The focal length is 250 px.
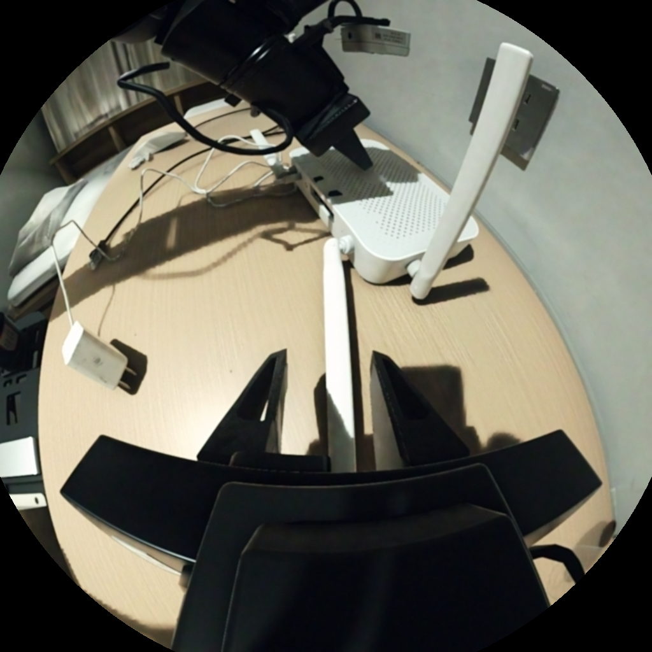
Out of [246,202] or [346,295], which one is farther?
[246,202]

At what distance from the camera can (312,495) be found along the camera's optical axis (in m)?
0.024

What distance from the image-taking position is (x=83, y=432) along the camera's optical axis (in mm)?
125

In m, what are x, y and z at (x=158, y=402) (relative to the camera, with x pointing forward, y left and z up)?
(0.144, 0.121, -0.055)

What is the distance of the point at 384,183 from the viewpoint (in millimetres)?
199

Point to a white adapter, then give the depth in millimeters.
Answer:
(110, 361), 124 millimeters

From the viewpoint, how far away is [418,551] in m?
0.012

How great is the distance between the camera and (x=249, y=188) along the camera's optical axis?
0.255 metres

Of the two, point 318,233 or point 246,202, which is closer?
point 318,233

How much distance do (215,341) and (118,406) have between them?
4.05 inches

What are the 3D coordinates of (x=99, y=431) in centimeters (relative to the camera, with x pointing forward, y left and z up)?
(12.8, 18.4, -8.6)

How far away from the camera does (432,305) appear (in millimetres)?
183

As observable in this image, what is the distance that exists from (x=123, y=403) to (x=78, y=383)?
7.3 cm

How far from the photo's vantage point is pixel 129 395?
0.474ft

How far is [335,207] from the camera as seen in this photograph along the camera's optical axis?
181mm

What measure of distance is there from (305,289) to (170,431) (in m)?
0.145

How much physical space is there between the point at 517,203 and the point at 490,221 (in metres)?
0.047

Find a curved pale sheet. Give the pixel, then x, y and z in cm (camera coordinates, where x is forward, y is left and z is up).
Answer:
(144, 148), at (35.5, 41.6, 40.8)

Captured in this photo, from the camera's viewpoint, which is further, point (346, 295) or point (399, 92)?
point (399, 92)

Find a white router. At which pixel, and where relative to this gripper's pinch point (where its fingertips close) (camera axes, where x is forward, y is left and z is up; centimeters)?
(432, 225), offset (6.2, -8.4, 9.6)

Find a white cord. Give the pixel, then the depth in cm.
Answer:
[95, 246], 18.9 cm
